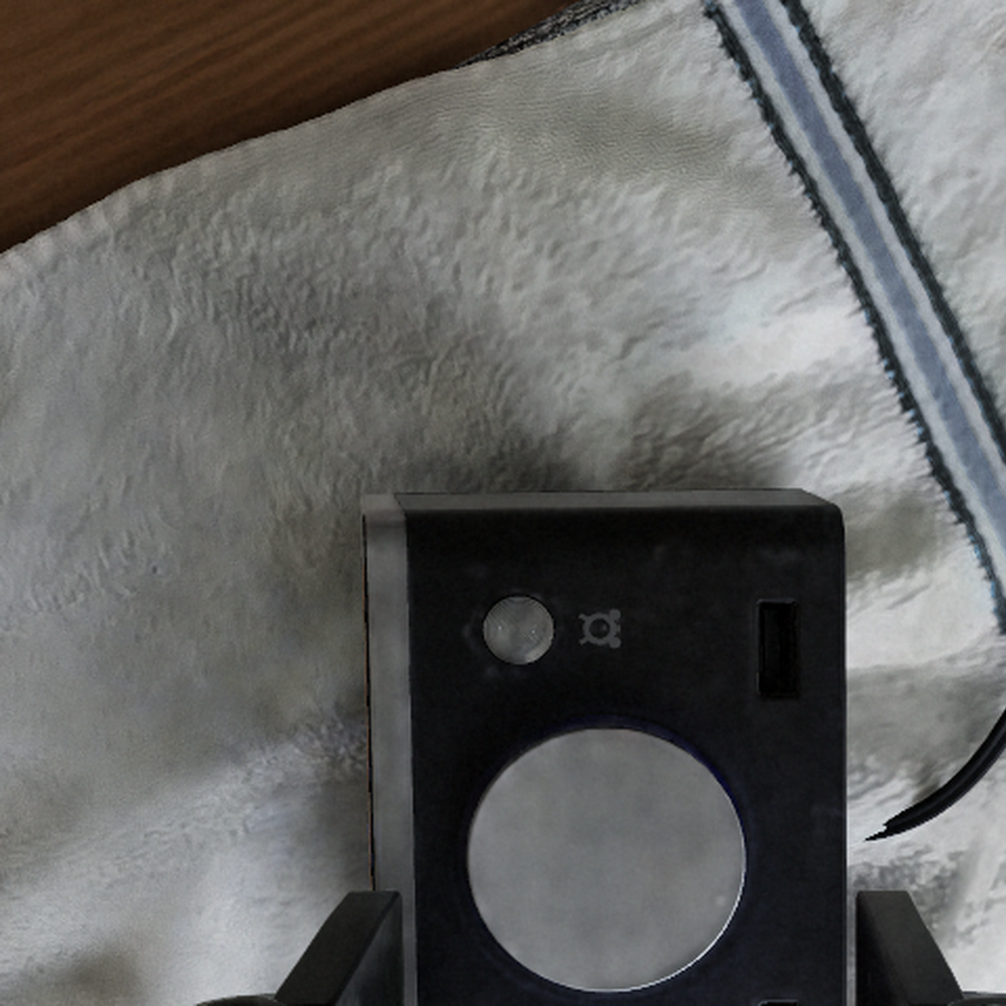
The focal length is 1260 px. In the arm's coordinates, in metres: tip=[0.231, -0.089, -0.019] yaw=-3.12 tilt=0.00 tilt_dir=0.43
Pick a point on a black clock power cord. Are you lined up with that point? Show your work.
Black clock power cord: pixel (954, 795)
Going straight down, the gripper lands at: (630, 935)
Offset right in the image ≈ 0.058 m
Offset up in the image ≈ 0.004 m
Image right, in the arm's axes = (cos(yaw), sin(yaw)) = (cos(-3.12), sin(-3.12)) = (-1.000, -0.022)
Image up, in the arm's axes = (-sin(yaw), cos(yaw)) = (0.022, -1.000)
Move = offset right × image right + offset up × image up = 0.058 × (-1.000, -0.022) + 0.004 × (0.022, -1.000) = (-0.058, -0.005) m
New position = tip + move = (0.231, -0.089) + (-0.058, -0.005) = (0.173, -0.094) m
Distance to move = √((-0.058)² + (-0.005)²) = 0.058 m
Lined up (within 0.02 m)? 0.058 ≥ 0.02, so no
